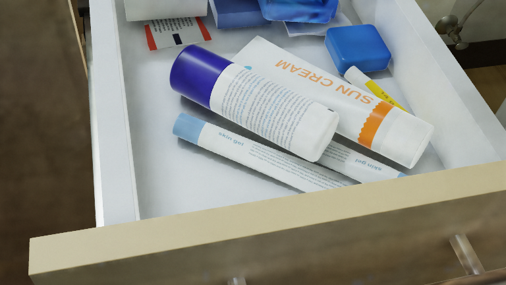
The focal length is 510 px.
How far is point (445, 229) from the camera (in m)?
0.271
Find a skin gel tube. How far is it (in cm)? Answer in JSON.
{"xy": [192, 129], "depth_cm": 34.1}
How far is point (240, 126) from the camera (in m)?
0.368
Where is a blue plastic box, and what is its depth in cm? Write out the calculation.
Location: (369, 48)
Edge pixels: (328, 51), (386, 46)
Apparent size = √((386 - 328)² + (51 - 46)²) = 58 px
Actual size ≈ 4.7 cm
Distance = focal length × actual size / apparent size = 510 × 4.7 / 58 = 41.3 cm
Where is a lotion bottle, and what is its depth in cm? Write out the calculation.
Location: (215, 76)
Edge pixels: (173, 61), (330, 140)
Apparent size = √((330 - 173)² + (140 - 61)²) = 176 px
Actual size ≈ 12.1 cm
Distance = focal length × actual size / apparent size = 510 × 12.1 / 176 = 35.1 cm
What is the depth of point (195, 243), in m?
0.219
